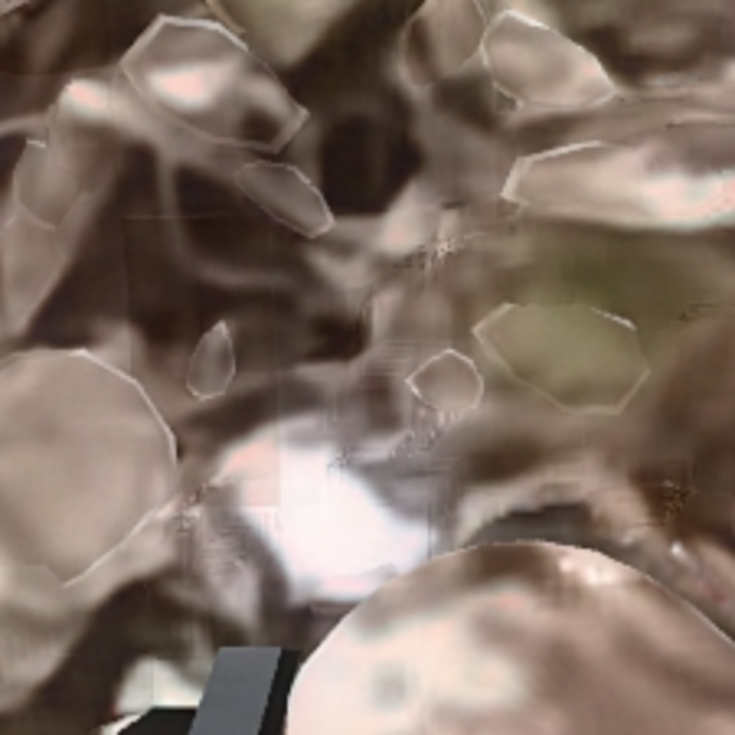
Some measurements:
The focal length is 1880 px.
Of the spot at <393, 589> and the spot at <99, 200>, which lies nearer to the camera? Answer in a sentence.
Comparing the spot at <393, 589> with the spot at <99, 200>, the nearer to the camera is the spot at <393, 589>.
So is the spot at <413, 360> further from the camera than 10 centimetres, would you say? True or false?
true
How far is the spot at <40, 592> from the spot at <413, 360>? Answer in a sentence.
Measured in 3D, the distance from the spot at <40, 592> to the spot at <413, 360> is 5.3 centimetres.
